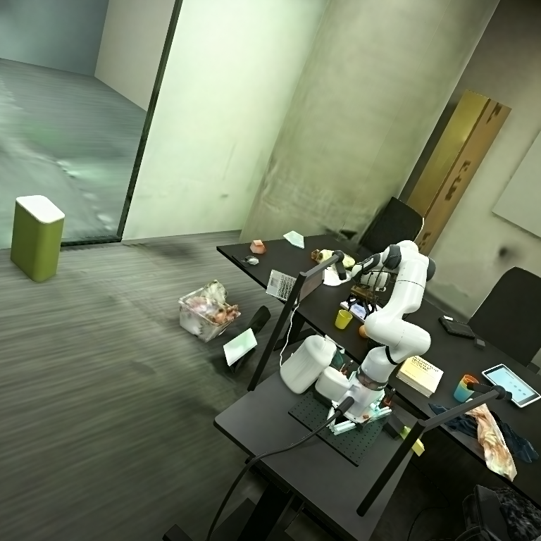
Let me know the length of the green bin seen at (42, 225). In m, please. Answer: around 0.57 m
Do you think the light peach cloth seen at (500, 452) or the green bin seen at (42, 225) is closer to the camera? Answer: The light peach cloth is closest.
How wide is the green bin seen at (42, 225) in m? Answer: 0.33 m or so.
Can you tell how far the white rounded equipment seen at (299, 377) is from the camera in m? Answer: 1.91 m.
